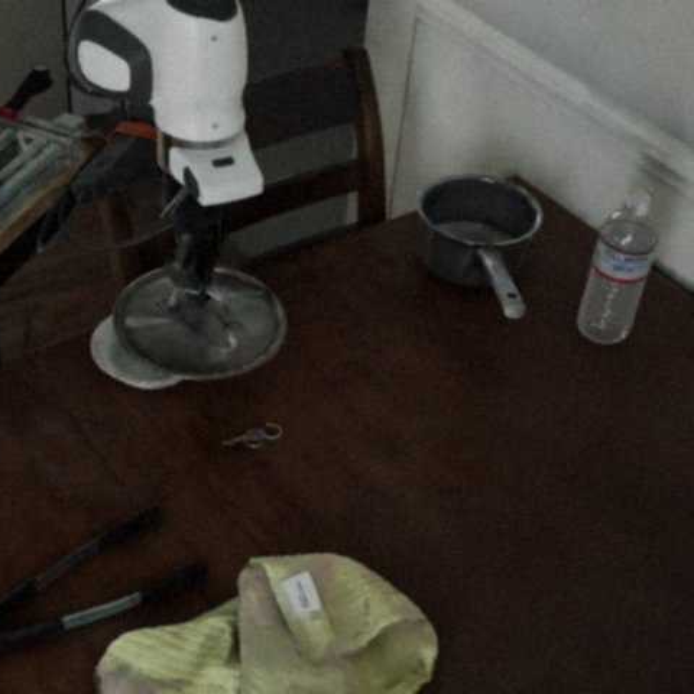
- the silver pot lid at (207, 349) or the pot at (460, 223) in front: silver pot lid
- the clear water bottle at (597, 318)_width (cm): 6
- camera depth of the clear water bottle at (597, 318) (cm): 146
